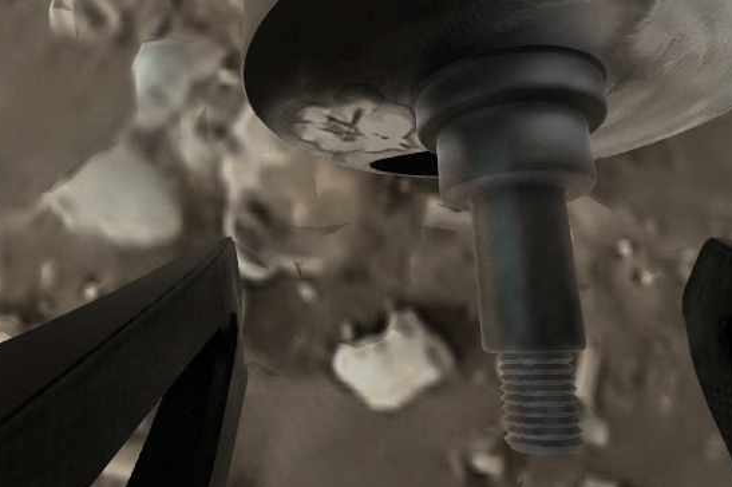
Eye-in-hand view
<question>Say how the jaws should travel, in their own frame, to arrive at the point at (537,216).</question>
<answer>12 millimetres to the right; 8 millimetres up; 5 millimetres forward</answer>
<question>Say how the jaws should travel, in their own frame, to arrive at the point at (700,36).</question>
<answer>36 millimetres to the right; 33 millimetres up; 16 millimetres forward</answer>
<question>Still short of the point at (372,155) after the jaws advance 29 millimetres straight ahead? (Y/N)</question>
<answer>Y</answer>
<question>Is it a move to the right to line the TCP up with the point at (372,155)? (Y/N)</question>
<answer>N</answer>
